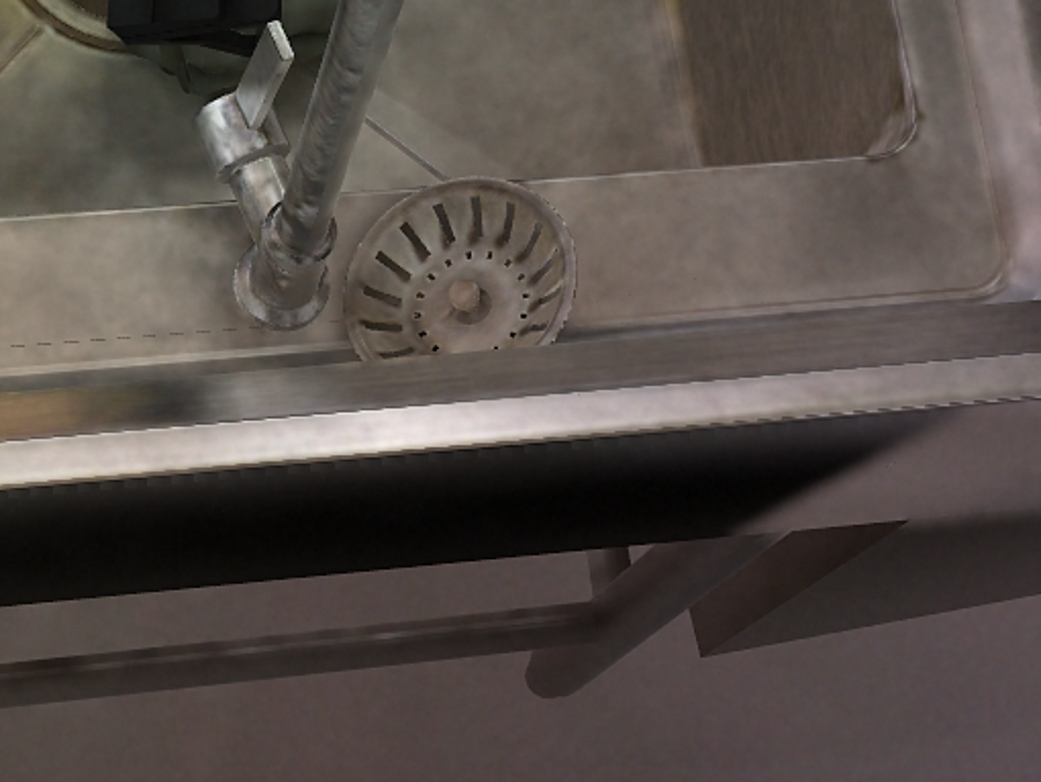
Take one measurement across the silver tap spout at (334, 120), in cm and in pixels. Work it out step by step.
True size ≈ 1.6 cm
Edges: (308, 111), (361, 129)
Size in pixels = √((361 − 308)² + (129 − 111)²) = 56 px
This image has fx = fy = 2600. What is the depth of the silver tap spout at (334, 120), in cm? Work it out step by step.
Depth = focal length × true size / size in pixels = 2600 × 1.6 / 56 = 74.3 cm
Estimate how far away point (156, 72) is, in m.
1.137
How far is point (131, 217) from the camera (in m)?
0.887
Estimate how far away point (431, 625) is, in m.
1.468
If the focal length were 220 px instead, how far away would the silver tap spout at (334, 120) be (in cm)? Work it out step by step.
Depth = focal length × true size / size in pixels = 220 × 1.6 / 56 = 6.3 cm
